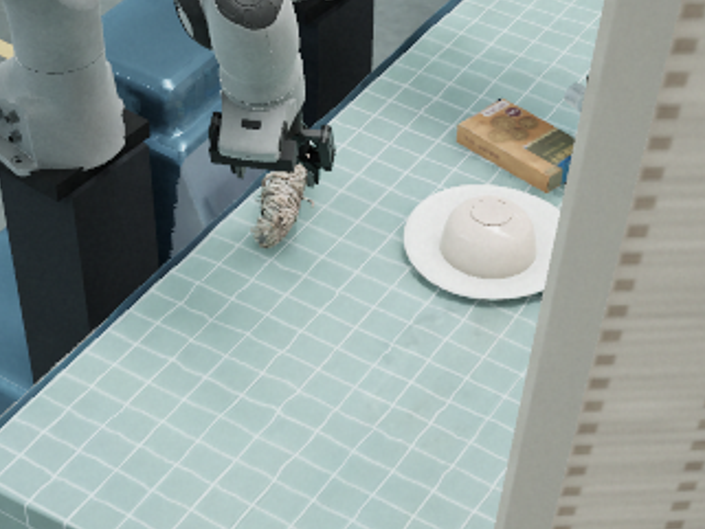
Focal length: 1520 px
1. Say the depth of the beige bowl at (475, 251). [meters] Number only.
1.76
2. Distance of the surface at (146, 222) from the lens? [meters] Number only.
2.03
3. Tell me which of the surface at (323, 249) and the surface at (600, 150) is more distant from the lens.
surface at (323, 249)
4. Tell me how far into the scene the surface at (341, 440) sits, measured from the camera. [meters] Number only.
1.59
